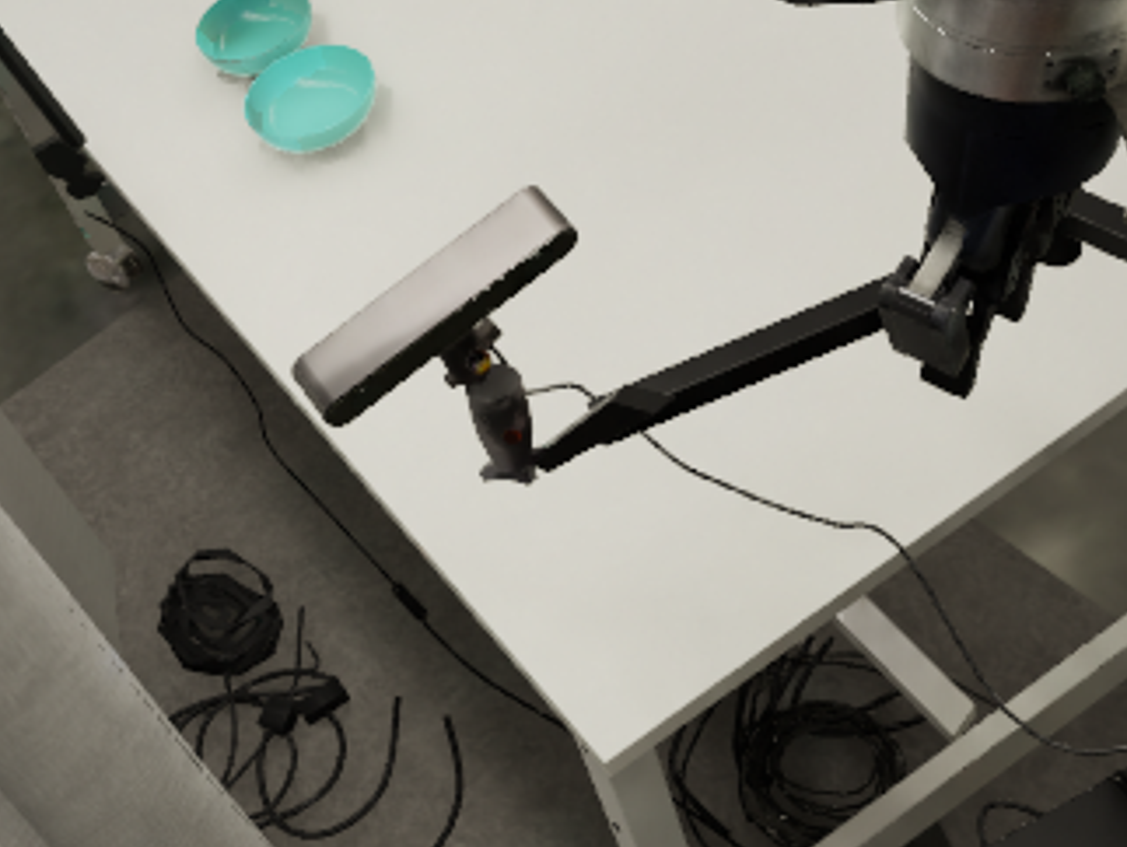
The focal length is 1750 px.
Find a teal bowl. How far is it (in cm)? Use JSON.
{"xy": [323, 113], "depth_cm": 193.4}
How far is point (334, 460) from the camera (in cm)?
263.3
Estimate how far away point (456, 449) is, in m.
1.603
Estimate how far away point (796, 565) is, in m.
1.432
